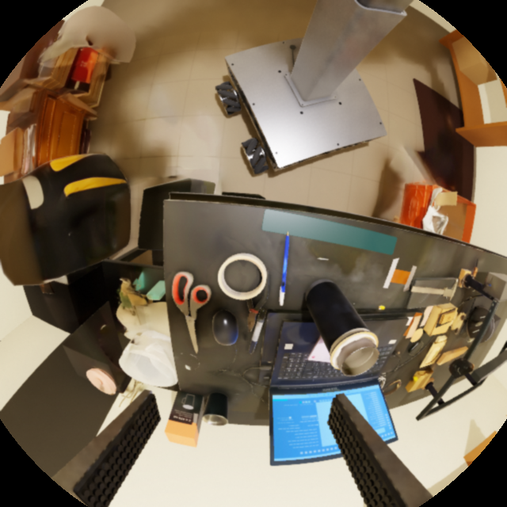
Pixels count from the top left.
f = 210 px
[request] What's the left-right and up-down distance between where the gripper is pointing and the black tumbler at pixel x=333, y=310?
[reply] right: 0.138 meters, then up: 0.000 meters
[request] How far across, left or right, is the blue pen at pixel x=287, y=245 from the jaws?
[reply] right: 0.072 meters
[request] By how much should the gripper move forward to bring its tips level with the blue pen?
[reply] about 0.299 meters
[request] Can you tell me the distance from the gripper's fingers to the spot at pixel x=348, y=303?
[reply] about 0.291 meters
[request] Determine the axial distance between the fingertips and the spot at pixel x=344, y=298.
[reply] about 0.248 meters
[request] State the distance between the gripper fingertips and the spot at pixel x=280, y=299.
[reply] about 0.345 meters
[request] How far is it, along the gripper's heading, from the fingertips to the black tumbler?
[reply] about 0.220 meters
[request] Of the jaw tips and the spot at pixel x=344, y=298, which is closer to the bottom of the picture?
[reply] the jaw tips
